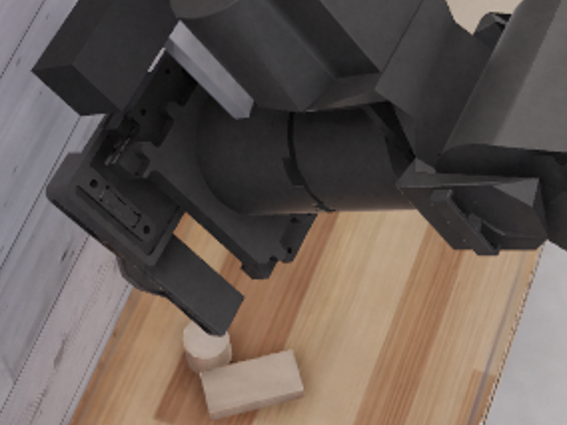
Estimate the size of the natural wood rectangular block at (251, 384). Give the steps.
Actual size ≈ 5.9 cm
Edge pixels: (205, 396), (299, 372)
Size in pixels = √((299 - 205)² + (396 - 372)²) = 97 px
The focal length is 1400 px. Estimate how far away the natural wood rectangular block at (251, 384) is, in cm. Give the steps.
Distance = focal length · actual size / size in pixels = 1400 · 5.9 / 97 = 85.2 cm
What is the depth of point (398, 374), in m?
0.884
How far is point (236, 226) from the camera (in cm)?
56.3
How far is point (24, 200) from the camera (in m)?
0.678
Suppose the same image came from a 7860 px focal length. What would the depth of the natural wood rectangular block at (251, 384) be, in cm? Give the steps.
Distance = focal length · actual size / size in pixels = 7860 · 5.9 / 97 = 478.1 cm
